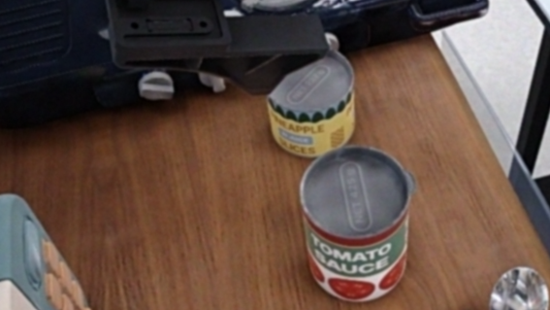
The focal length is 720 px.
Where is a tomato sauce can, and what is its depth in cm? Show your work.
Pixel: (370, 199)
Edge pixels: (342, 298), (364, 145)
Size in pixels = sqrt((364 - 342)^2 + (298 - 145)^2) = 155 px
Real size: about 10.2 cm
Distance from the camera = focal length * real size / size in pixels = 720 * 10.2 / 155 = 47.4 cm
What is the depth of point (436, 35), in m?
1.587
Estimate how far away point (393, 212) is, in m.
0.429
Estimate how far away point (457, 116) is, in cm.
57.0
